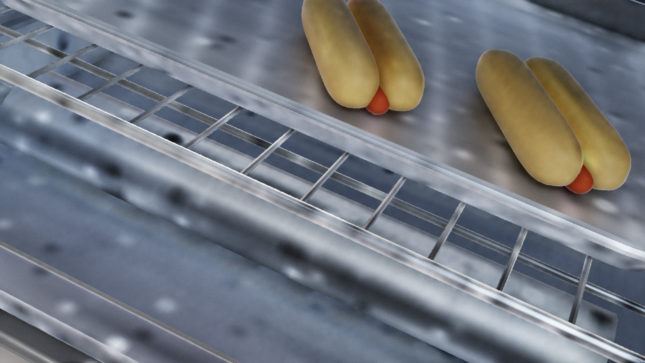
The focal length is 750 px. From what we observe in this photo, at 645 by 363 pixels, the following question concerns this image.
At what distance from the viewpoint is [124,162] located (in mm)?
276

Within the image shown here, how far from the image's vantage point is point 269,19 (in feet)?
0.956

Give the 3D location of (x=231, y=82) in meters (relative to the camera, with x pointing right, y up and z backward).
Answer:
(-0.027, 0.029, -0.220)

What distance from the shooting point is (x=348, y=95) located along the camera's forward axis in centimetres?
23.6

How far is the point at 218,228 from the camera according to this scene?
26.6 cm

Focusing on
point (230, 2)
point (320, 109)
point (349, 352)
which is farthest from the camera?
point (230, 2)

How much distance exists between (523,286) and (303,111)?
9.8cm

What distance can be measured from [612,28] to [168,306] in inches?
9.63

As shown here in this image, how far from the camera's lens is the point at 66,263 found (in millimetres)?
271

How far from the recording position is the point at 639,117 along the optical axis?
28.6cm

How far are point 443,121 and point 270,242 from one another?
0.072 m

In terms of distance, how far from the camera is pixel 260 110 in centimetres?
23.0

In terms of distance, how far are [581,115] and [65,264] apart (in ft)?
0.604

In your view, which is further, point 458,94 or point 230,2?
point 230,2

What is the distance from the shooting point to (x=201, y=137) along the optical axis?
21.8cm

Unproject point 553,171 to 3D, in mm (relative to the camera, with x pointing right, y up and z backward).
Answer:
(68, 3, -221)

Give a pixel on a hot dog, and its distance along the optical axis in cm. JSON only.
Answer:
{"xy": [560, 130], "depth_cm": 22.6}

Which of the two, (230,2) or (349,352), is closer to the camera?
(349,352)
